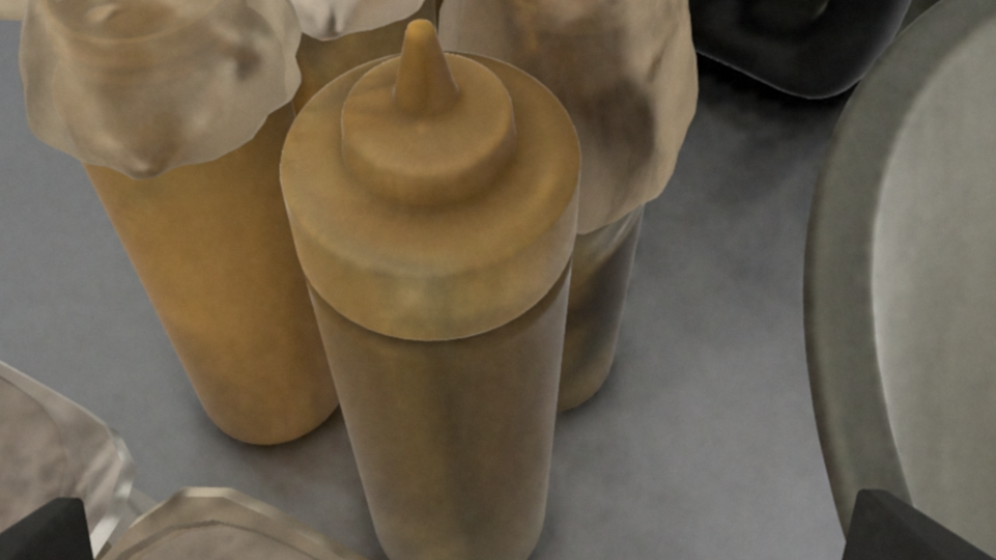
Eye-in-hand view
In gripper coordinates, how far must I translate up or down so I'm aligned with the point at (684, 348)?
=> You'd move 117 millimeters down.
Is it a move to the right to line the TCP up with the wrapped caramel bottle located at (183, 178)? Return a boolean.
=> false
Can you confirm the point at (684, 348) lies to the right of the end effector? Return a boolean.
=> true
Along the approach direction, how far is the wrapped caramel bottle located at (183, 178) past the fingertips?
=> 111 millimeters.
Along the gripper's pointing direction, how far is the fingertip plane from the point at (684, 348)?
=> I'd say 207 millimeters.
